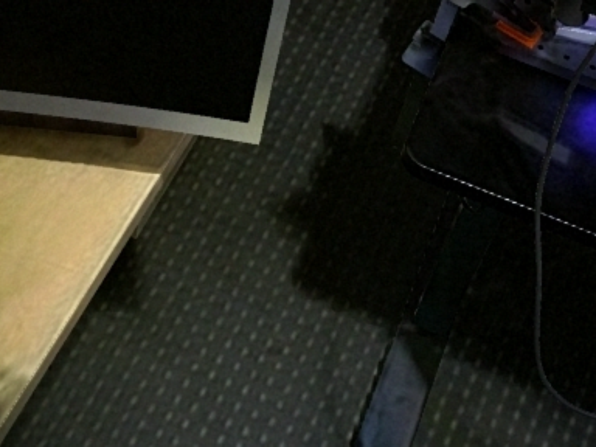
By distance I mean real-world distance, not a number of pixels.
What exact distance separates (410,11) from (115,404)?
2.893 ft

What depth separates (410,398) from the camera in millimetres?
1768

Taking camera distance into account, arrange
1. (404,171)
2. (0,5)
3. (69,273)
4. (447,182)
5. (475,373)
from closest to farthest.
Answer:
(0,5) → (69,273) → (447,182) → (475,373) → (404,171)

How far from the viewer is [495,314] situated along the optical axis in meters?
1.960

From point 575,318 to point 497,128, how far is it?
2.787 feet

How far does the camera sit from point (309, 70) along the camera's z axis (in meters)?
2.165

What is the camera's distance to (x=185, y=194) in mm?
1991

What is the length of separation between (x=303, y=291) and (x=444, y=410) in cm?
26.2

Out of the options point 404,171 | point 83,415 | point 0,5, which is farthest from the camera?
point 404,171

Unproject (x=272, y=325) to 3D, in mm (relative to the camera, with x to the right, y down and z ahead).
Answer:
(-36, 142, 1890)

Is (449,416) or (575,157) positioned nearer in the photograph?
(575,157)

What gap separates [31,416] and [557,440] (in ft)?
2.333

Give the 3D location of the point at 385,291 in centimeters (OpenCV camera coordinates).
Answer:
(12.7, 9.7, 195.2)

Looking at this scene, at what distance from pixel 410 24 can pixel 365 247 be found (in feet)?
1.526

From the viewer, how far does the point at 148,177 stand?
41.94 inches

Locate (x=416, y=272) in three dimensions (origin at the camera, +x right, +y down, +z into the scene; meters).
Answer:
(0.174, 0.072, 1.979)

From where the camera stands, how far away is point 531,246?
203.9 centimetres

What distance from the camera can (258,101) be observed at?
3.012ft

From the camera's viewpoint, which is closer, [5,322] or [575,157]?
[5,322]

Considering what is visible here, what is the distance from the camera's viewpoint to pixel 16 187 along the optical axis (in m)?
1.041

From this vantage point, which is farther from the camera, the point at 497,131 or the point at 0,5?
the point at 497,131

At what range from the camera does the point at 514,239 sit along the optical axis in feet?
6.696

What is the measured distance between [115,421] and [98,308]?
172 mm
